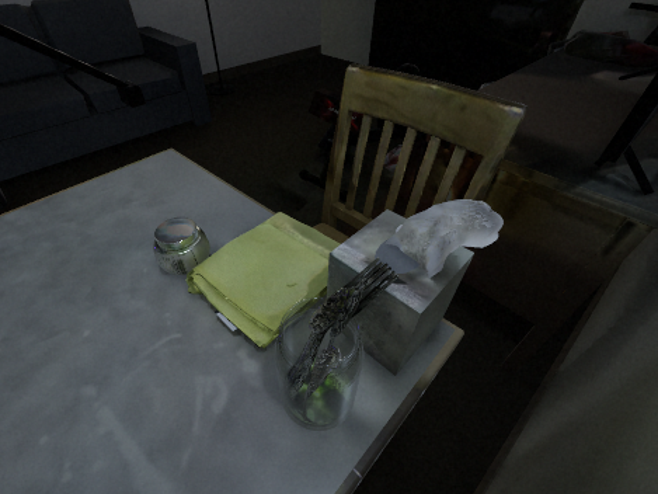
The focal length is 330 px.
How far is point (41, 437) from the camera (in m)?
0.348
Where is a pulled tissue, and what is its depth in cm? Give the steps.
Location: (452, 226)
Edge pixels: (406, 254), (490, 207)
Size in the image = √((490 − 406)² + (254 − 207)²) = 96 px
True size ≈ 9.6 cm
Distance = focal length × true size / size in the image = 330 × 9.6 / 96 = 33.0 cm
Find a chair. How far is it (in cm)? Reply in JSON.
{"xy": [369, 97], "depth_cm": 80.9}
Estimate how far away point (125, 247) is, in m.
0.558
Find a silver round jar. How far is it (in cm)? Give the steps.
Location: (185, 263)
Edge pixels: (157, 261), (210, 244)
Size in the image = √((210 − 157)² + (261 − 244)²) = 56 px
True size ≈ 8.1 cm
Distance = focal length × true size / size in the image = 330 × 8.1 / 56 = 47.7 cm
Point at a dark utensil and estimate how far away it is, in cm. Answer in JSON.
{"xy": [357, 296], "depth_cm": 27.0}
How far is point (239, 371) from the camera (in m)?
0.395
